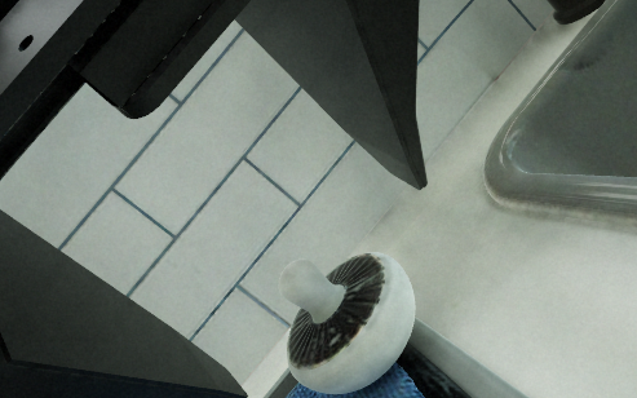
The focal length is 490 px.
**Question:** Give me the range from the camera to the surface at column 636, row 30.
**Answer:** About 20.9 cm.

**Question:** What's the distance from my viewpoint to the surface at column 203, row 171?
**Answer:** About 22.8 cm.

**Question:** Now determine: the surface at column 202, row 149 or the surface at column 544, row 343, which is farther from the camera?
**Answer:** The surface at column 202, row 149.

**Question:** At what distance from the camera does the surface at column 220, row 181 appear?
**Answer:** About 23.0 cm.

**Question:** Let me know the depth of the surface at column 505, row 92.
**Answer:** About 24.3 cm.

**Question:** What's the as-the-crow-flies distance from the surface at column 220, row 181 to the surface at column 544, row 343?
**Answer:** About 15.5 cm.

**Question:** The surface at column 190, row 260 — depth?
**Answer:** About 23.0 cm.

